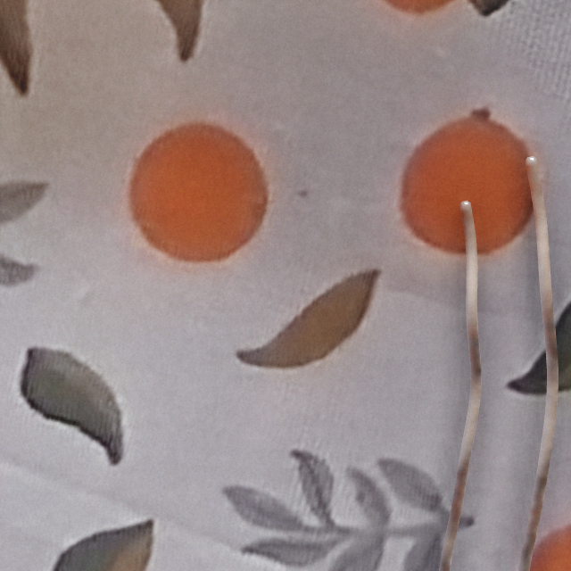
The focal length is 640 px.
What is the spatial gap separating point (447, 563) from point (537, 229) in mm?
55

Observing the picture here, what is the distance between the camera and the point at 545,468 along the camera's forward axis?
0.322 feet

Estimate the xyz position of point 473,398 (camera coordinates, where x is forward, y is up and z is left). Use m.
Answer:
(0.101, -0.018, -0.030)

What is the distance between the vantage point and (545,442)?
0.098m

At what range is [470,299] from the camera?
0.324 feet

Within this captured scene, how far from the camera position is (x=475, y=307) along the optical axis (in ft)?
0.324

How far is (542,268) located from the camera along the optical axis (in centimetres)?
9.7

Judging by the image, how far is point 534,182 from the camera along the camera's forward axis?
0.097m

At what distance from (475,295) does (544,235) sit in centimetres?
1.4

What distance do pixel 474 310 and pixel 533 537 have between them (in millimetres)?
37

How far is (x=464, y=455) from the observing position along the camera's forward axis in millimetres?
100

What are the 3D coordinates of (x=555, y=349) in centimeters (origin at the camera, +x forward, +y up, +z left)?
(9.8, -1.0, -4.2)

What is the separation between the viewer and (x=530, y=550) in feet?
0.330

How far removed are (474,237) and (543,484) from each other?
40 millimetres
